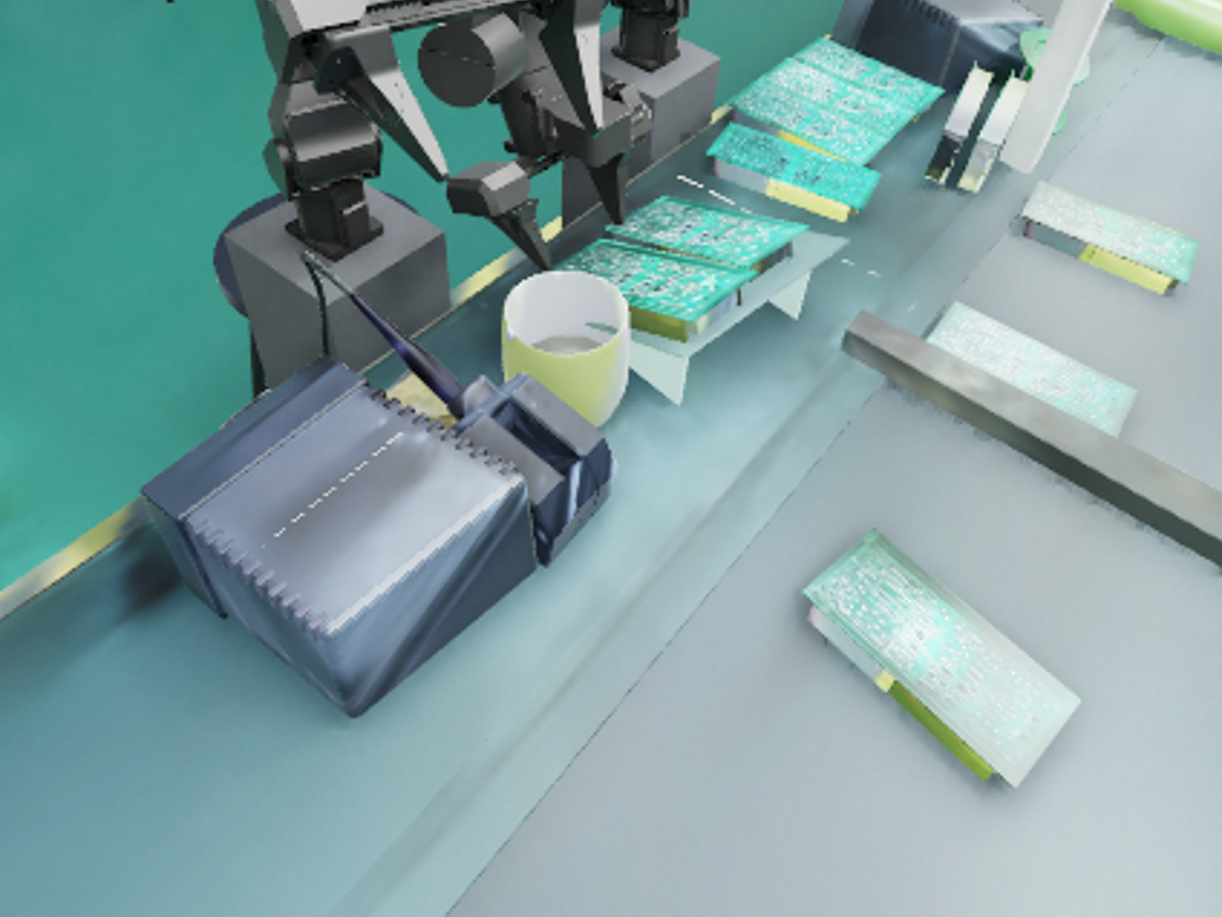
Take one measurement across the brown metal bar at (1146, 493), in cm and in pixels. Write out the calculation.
Actual span ≈ 5.5 cm
Edge pixels: (1133, 517), (1164, 461)
Span in the image = √((1164 - 1133)² + (517 - 461)²) = 64 px
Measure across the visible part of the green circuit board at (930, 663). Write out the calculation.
Actual span ≈ 8.6 cm
Edge pixels: (897, 703), (974, 611)
Span in the image = √((974 - 897)² + (703 - 611)²) = 120 px
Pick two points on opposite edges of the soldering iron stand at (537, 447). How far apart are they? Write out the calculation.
Actual span ≈ 11.8 cm
Edge pixels: (498, 387), (587, 523)
Span in the image = √((587 - 498)² + (523 - 387)²) = 163 px
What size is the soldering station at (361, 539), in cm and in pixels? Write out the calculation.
Actual span ≈ 19.6 cm
Edge pixels: (250, 406), (447, 642)
Span in the image = √((447 - 250)² + (642 - 406)²) = 307 px
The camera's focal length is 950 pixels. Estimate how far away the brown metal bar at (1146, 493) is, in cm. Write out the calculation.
Depth = focal length × actual span / span in the image = 950 × 5.5 / 64 = 81.6 cm
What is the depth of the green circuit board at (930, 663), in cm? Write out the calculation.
Depth = focal length × actual span / span in the image = 950 × 8.6 / 120 = 68.1 cm
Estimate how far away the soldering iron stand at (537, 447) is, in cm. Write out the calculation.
Depth = focal length × actual span / span in the image = 950 × 11.8 / 163 = 68.8 cm
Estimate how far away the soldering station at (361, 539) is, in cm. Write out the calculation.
Depth = focal length × actual span / span in the image = 950 × 19.6 / 307 = 60.7 cm
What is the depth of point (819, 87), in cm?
114.0
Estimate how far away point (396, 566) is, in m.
0.547
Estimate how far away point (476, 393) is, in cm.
66.2
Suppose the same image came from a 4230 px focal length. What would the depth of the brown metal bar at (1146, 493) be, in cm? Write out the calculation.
Depth = focal length × actual span / span in the image = 4230 × 5.5 / 64 = 363.5 cm
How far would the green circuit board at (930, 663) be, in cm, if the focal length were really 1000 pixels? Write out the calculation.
Depth = focal length × actual span / span in the image = 1000 × 8.6 / 120 = 71.7 cm
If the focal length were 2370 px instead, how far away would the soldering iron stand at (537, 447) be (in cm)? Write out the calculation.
Depth = focal length × actual span / span in the image = 2370 × 11.8 / 163 = 171.6 cm
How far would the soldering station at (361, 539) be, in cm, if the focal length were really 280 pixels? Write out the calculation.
Depth = focal length × actual span / span in the image = 280 × 19.6 / 307 = 17.9 cm
